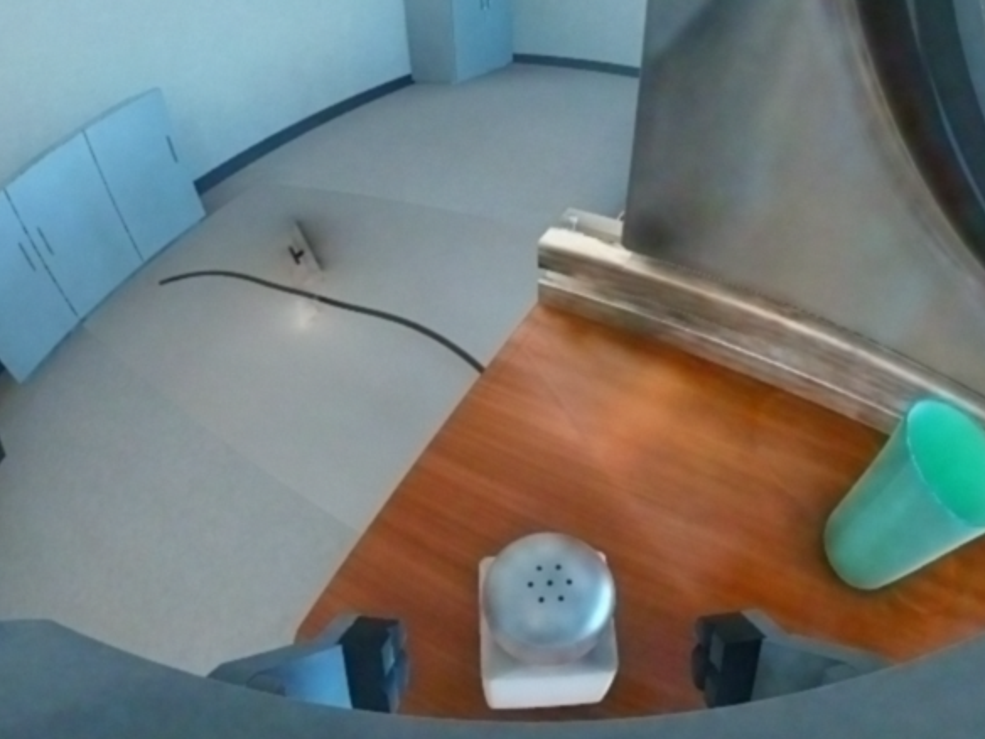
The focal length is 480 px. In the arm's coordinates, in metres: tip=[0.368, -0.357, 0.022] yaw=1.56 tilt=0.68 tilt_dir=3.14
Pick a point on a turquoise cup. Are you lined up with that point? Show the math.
Turquoise cup: at (877, 542)
Where the gripper would land, going straight down: (545, 673)
Offset right in the image ≈ 0.111 m
Offset up in the image ≈ 0.026 m
Image right, in the arm's axes = (cos(yaw), sin(yaw)) = (cos(1.56), sin(1.56)) = (0.011, 1.000)
Image up, in the arm's axes = (-sin(yaw), cos(yaw)) = (-1.000, 0.011)
Move = offset right × image right + offset up × image up = 0.111 × (0.011, 1.000) + 0.026 × (-1.000, 0.011) = (-0.025, 0.111) m
Target = tip + move = (0.368, -0.357) + (-0.025, 0.111) = (0.343, -0.246) m
Distance to move = √((-0.025)² + 0.111²) = 0.114 m
Lined up (within 0.02 m)? 0.114 ≥ 0.02, so no
